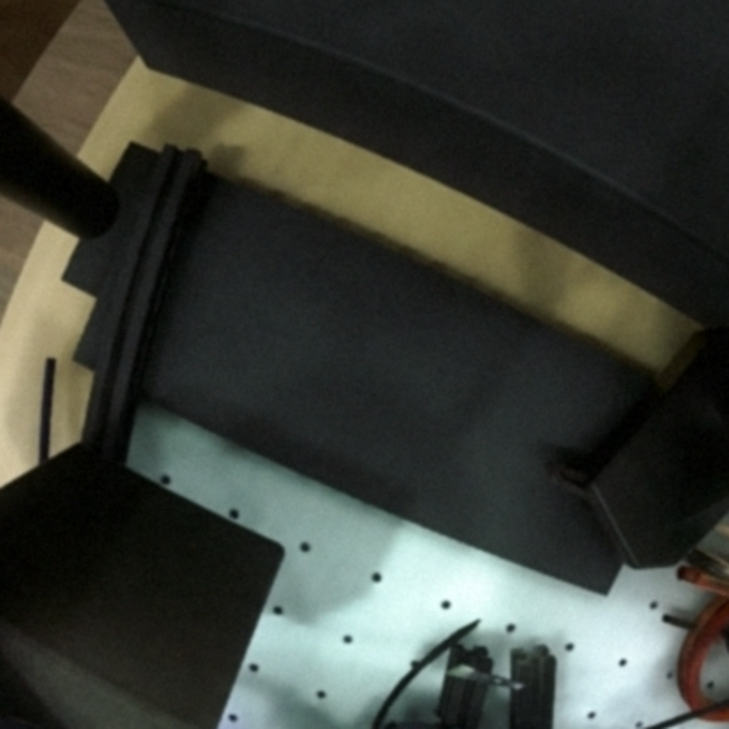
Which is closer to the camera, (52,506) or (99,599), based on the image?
(99,599)

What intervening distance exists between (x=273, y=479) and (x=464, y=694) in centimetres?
15.3

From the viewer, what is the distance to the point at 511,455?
10.53 inches

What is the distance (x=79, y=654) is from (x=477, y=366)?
0.698 feet

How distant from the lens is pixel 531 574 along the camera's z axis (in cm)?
27.3

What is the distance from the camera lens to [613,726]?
0.887 ft

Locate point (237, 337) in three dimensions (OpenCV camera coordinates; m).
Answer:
(-0.063, -0.013, 0.269)

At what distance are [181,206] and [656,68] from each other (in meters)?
0.233

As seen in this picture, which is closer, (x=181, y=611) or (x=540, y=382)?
(x=181, y=611)

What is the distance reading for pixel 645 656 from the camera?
271 millimetres

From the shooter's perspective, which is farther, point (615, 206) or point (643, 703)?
point (643, 703)

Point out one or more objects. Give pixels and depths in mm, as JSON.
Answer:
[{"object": "dark angular block", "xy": [663, 463], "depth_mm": 243}, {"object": "orange cord", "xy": [694, 697], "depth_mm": 253}]

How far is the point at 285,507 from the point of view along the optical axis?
273 mm

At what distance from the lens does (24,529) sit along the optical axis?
0.576 ft

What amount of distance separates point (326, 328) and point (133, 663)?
0.174m

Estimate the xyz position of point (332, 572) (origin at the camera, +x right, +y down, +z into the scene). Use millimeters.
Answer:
(-18, 107, 272)

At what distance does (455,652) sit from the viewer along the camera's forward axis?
264mm

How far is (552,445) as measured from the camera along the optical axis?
0.878ft
